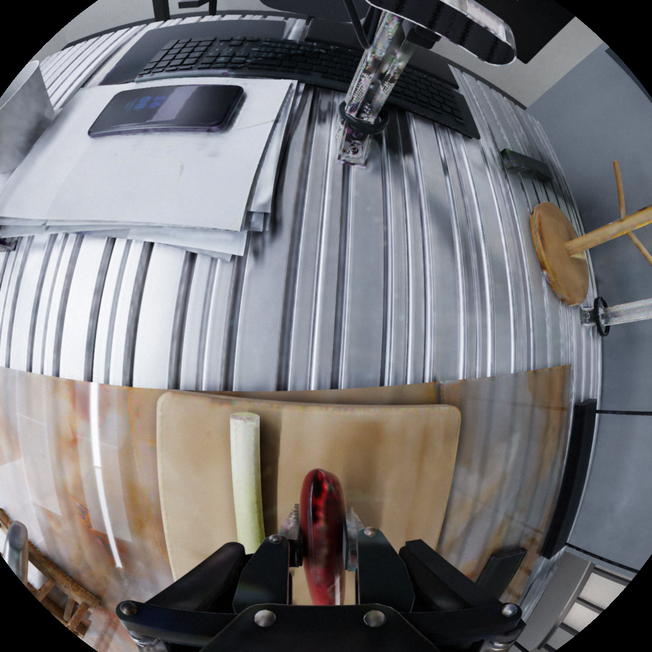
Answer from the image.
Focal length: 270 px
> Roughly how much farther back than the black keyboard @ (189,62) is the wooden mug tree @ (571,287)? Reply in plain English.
Estimated 8.2 cm.
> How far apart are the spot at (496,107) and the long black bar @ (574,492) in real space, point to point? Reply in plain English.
It's about 68.8 cm.
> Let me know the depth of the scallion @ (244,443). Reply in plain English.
Its depth is about 14.2 cm.
